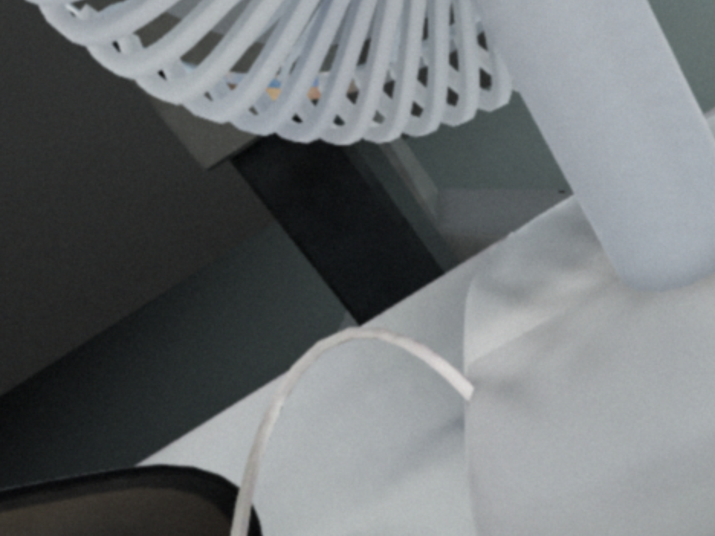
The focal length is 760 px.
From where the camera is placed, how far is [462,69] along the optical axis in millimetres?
153

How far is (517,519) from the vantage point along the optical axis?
0.11 metres

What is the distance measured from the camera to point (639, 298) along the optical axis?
130 millimetres

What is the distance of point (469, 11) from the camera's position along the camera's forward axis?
14.2 cm

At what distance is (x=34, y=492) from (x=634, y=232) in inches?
4.14

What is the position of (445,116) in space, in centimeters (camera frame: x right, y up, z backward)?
(2.1, 3.6, -17.4)

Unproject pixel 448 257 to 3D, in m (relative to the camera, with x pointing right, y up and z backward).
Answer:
(0.116, 0.015, -0.937)

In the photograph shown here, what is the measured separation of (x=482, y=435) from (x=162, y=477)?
61 mm

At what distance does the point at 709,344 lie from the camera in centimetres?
11.1

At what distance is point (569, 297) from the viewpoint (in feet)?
0.47

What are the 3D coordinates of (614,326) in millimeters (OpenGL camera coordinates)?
(45, -10, -128)

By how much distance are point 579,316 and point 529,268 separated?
0.091 feet

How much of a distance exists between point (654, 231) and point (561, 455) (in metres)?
0.04

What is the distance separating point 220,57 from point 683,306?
0.09 meters

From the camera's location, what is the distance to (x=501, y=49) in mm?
124

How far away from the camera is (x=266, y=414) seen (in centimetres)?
16.2

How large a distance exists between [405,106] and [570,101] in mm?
42

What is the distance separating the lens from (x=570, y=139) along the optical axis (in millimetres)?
122
